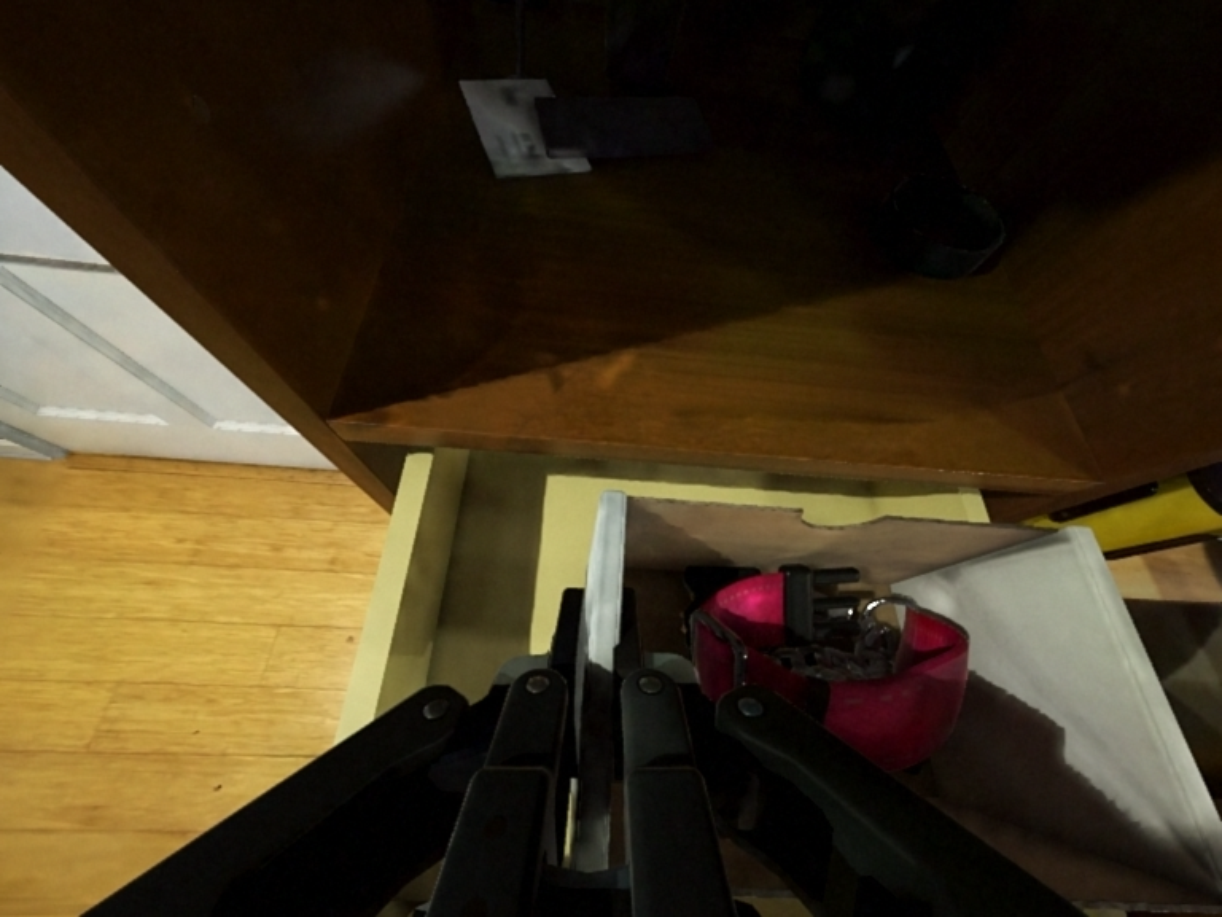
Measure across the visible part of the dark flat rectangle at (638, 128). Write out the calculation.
Real size ≈ 10.4 cm
Opposite edges: (539, 128), (708, 128)
Size in the image = 708 - 539 = 169 px
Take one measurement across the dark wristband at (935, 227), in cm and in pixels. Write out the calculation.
Real size ≈ 6.1 cm
Opposite edges: (887, 193), (982, 260)
Size in the image = √((982 - 887)² + (260 - 193)²) = 116 px
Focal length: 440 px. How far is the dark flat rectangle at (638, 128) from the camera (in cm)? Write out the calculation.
Depth = focal length · real size / size in the image = 440 · 10.4 / 169 = 27.1 cm
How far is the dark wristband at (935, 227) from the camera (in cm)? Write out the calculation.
Depth = focal length · real size / size in the image = 440 · 6.1 / 116 = 23.1 cm
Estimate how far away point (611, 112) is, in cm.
26.1
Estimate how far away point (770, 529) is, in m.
0.140
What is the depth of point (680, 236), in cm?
23.4
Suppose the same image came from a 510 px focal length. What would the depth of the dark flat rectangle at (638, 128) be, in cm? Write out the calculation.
Depth = focal length · real size / size in the image = 510 · 10.4 / 169 = 31.4 cm
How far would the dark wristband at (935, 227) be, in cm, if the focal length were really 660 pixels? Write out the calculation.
Depth = focal length · real size / size in the image = 660 · 6.1 / 116 = 34.7 cm
